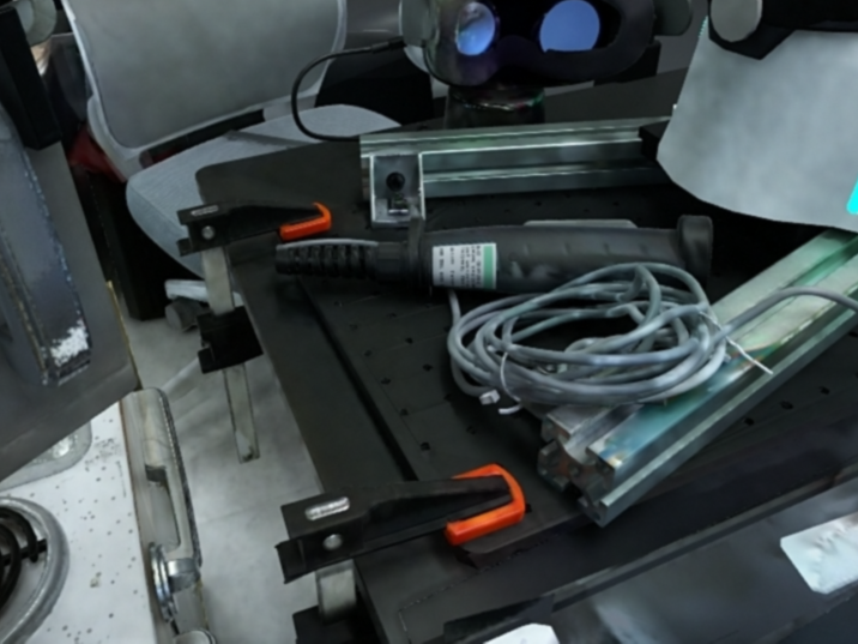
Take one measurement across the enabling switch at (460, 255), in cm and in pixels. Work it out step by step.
True size ≈ 25.6 cm
Edge pixels: (275, 255), (711, 257)
Apparent size = √((711 − 275)² + (257 − 255)²) = 436 px
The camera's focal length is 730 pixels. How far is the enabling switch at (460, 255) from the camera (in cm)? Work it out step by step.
Depth = focal length × true size ÷ apparent size = 730 × 25.6 ÷ 436 = 42.9 cm
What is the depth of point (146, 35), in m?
1.12
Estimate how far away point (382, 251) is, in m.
0.45
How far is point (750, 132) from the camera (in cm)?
41.5
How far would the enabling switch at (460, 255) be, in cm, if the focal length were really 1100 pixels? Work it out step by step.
Depth = focal length × true size ÷ apparent size = 1100 × 25.6 ÷ 436 = 64.6 cm
